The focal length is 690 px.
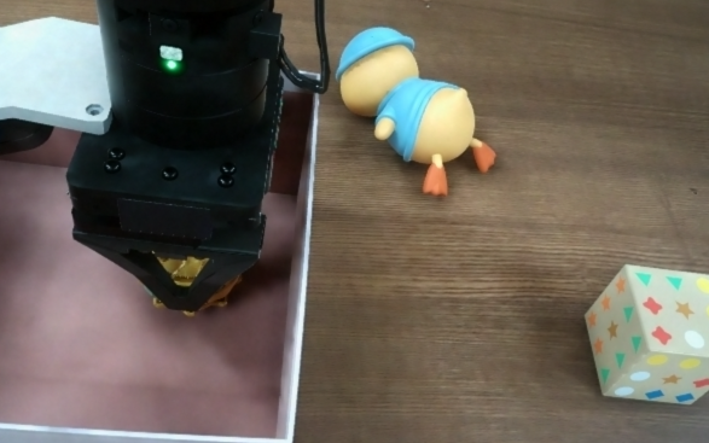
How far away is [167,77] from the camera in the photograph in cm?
21.6

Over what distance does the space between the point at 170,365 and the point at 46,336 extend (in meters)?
0.06

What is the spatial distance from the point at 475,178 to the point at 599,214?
0.270ft

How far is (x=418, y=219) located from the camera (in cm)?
41.1

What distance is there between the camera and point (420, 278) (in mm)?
383

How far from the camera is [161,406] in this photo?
31.0 centimetres

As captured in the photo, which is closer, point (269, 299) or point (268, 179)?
point (268, 179)

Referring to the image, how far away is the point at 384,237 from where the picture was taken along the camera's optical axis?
398mm

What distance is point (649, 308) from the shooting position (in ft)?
1.09

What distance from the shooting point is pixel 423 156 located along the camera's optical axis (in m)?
0.42

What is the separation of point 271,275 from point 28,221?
5.14 inches

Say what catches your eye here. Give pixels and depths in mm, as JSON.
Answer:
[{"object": "yellow duck toy", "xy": [376, 54], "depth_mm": 432}, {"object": "patterned cube", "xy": [686, 330], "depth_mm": 327}]

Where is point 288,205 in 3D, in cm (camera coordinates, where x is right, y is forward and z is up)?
(-3.8, 39.7, 0.9)

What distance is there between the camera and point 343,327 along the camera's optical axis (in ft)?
1.17

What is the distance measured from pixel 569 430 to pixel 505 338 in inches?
2.19

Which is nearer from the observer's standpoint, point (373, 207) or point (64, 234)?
point (64, 234)

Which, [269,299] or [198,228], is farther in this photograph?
[269,299]

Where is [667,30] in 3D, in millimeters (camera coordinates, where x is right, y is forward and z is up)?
(270, 596, 165)
